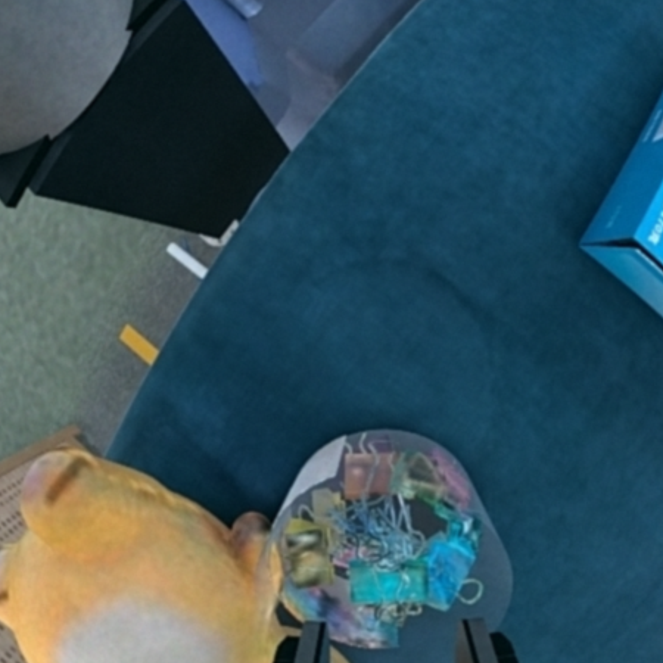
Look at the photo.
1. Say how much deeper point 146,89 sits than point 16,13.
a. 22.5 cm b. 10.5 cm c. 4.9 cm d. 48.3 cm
b.
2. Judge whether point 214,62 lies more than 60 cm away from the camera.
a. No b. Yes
a.
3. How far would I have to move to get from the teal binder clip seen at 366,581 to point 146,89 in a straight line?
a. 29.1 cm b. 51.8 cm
a.
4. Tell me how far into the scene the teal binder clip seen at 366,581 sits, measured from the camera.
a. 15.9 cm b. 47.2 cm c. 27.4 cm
a.
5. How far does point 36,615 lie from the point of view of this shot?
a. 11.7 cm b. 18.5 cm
a.
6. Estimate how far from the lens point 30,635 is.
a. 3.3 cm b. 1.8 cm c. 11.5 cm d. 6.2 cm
c.
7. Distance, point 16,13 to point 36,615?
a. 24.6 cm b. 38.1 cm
a.
